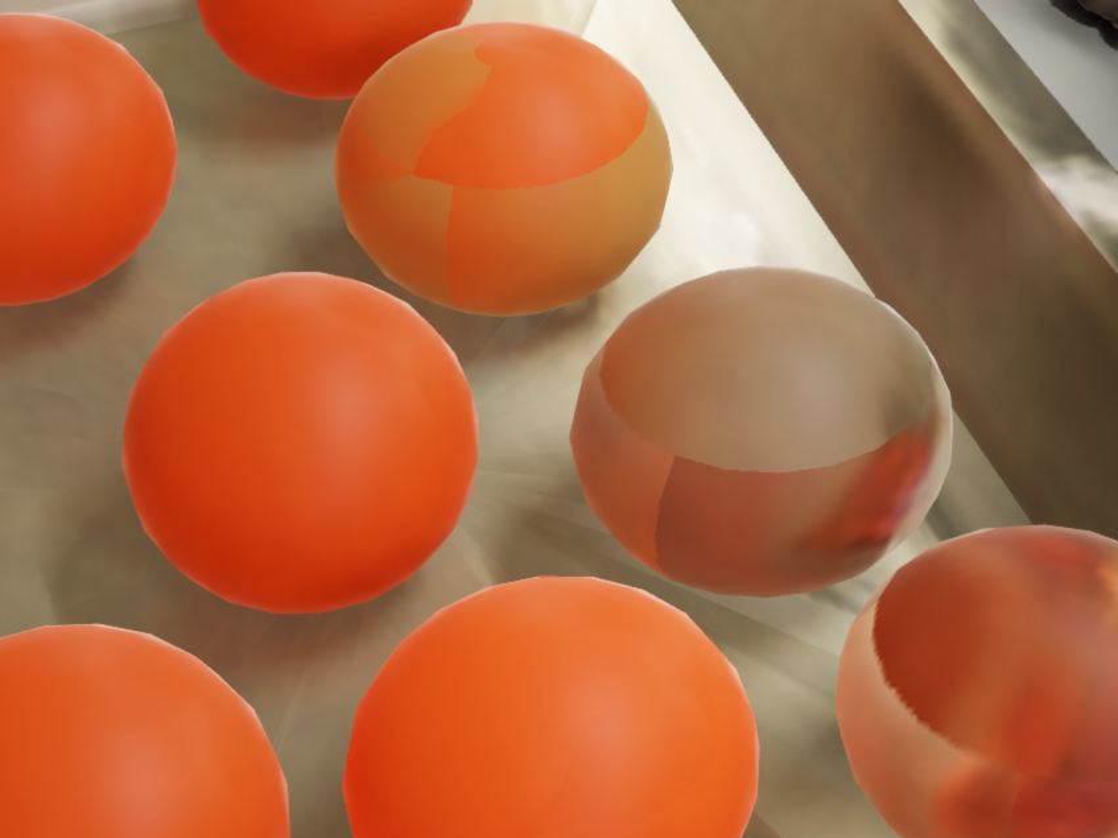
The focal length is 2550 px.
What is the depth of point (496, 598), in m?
0.382
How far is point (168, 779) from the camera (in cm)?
36.1
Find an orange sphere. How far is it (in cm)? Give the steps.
Pixel: (512, 816)
Edges: (344, 771), (758, 771)
Size in pixels = 758 − 344 = 414 px
True size ≈ 6.1 cm
Distance from the camera = focal length × true size ÷ size in pixels = 2550 × 6.1 ÷ 414 = 37.6 cm
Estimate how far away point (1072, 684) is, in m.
0.366
